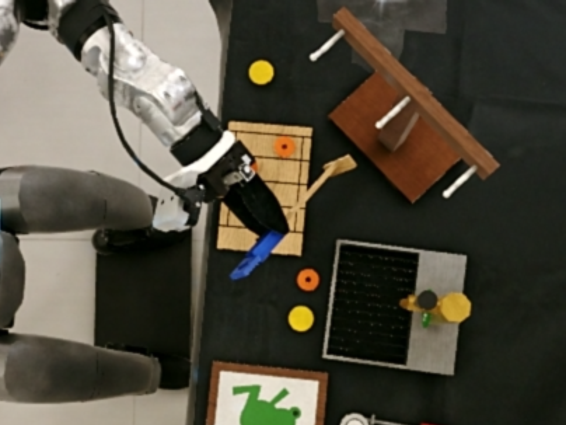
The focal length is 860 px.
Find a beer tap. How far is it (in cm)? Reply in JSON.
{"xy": [425, 340], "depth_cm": 102.8}
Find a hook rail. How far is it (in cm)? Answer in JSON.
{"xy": [415, 153], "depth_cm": 105.8}
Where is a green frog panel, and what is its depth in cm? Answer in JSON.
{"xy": [243, 407], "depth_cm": 104.9}
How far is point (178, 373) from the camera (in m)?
1.79
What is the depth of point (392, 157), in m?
1.06
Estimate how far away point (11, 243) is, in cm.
113.2
